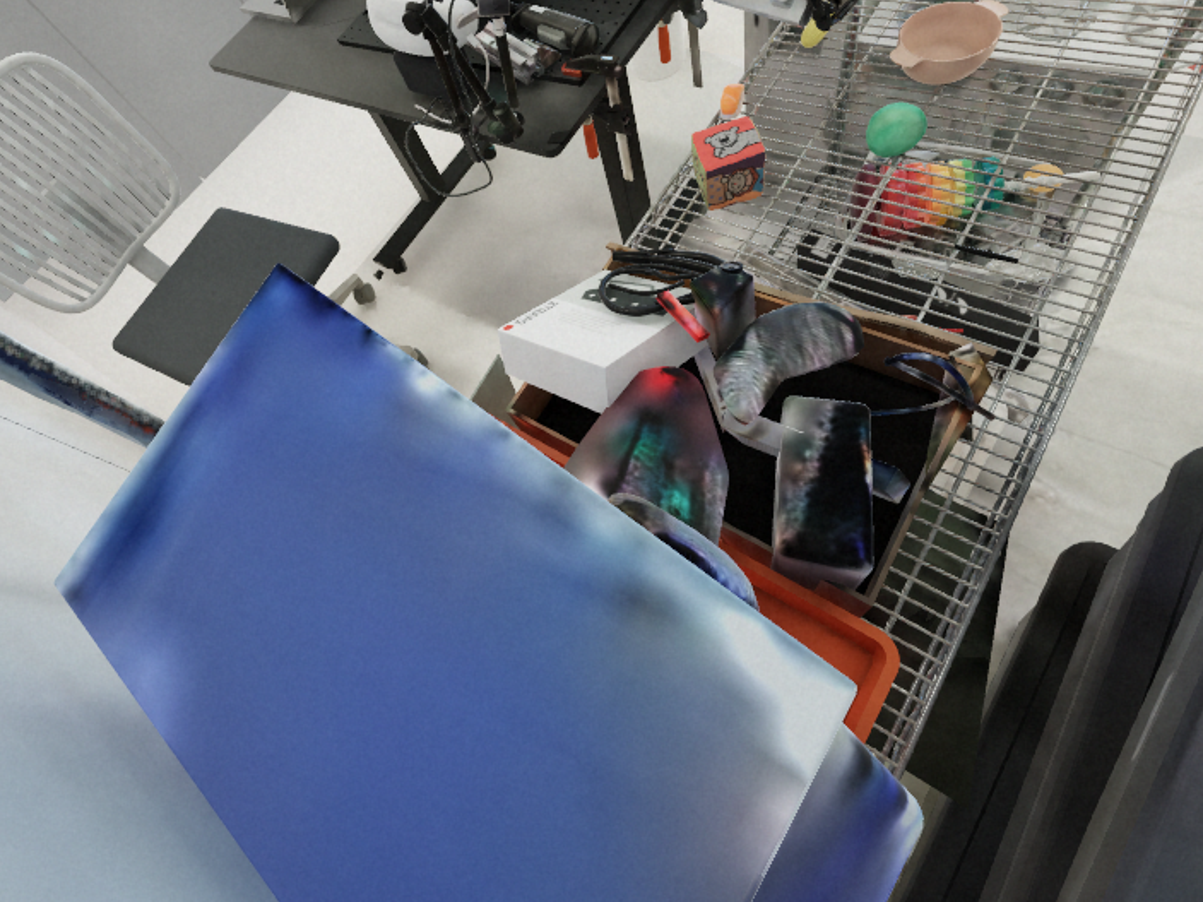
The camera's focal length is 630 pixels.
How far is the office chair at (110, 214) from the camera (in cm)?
150.7
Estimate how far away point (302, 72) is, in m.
1.325
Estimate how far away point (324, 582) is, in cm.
25.0
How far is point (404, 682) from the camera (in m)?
0.229
